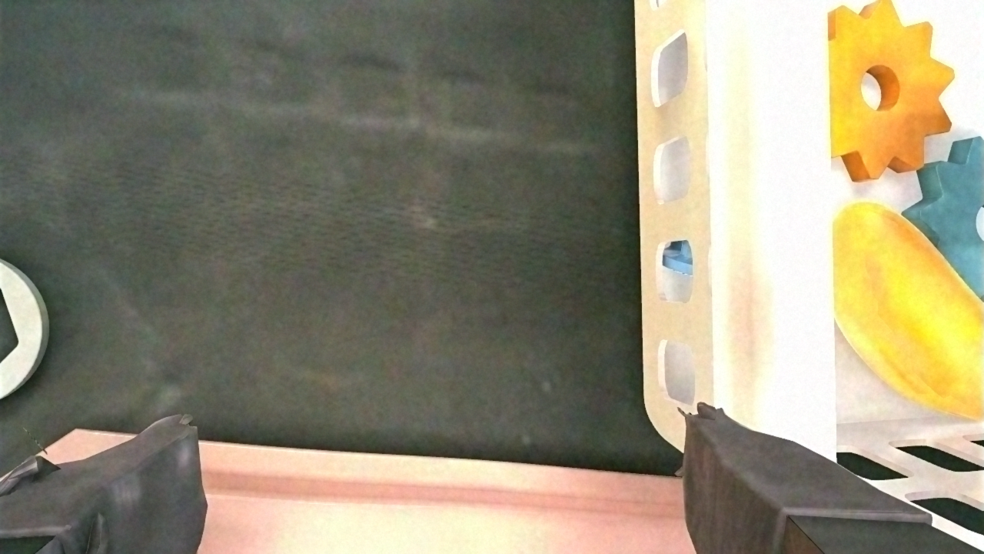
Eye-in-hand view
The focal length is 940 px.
How far ahead along the tool axis is the orange gear @ (904, 60) from the TCP? Report lengths in centimetres. No need to be exact. Format: JSON
=> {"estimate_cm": 19}
Need to know: does aligning with the pale green toy @ (17, 368) require a leftward move of the jaws? Format: JSON
=> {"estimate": true}
Would a 20 cm advance of the TCP along its approach vector fall short of the pale green toy @ (17, 368)? Format: JSON
=> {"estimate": false}
Do we move right or left to line up with the point at (968, 224)? Format: JSON
=> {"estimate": "right"}
In order to align with the orange gear @ (904, 60), should the arm translate left or right? Format: JSON
=> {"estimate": "right"}
Please estimate the fingertips' distance from the point at (616, 433). Report lengths in centimetres. No need to be exact. Format: JSON
=> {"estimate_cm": 17}
Left of the end effector or right of it, where's the point at (835, 48)? Format: JSON
=> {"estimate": "right"}
